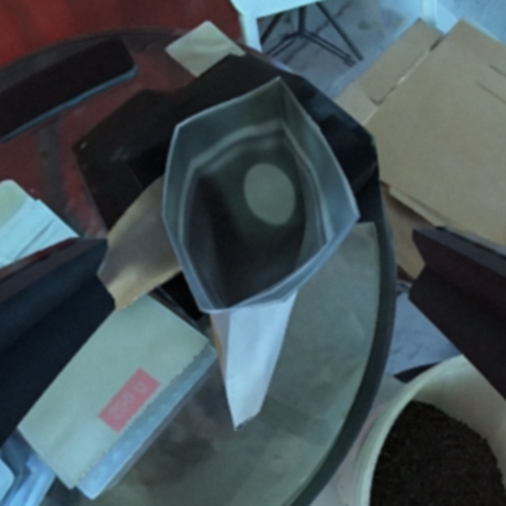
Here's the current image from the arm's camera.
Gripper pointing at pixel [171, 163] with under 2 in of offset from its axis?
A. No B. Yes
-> B. Yes
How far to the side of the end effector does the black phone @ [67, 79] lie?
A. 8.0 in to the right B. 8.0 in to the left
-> B. 8.0 in to the left
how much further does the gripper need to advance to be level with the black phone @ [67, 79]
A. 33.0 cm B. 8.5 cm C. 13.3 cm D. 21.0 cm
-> A. 33.0 cm
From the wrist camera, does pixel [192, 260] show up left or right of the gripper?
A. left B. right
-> A. left
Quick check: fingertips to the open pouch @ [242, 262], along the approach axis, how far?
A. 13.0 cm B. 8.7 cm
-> B. 8.7 cm
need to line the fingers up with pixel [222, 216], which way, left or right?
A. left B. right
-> A. left
